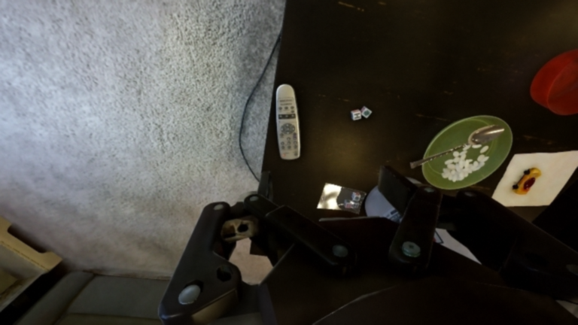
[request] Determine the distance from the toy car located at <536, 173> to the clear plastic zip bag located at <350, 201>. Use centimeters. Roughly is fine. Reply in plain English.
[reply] Roughly 44 centimeters in a straight line.
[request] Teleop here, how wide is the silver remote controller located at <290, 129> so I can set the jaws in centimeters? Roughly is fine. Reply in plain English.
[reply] Approximately 4 centimeters.
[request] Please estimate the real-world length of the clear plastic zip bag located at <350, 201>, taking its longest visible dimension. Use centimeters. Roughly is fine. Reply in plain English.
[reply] It's about 11 centimeters long.
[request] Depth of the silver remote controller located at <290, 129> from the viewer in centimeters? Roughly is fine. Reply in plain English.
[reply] The silver remote controller located at <290, 129> sits about 42 centimeters away.
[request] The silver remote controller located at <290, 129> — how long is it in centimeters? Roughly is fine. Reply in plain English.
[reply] Probably 17 centimeters.
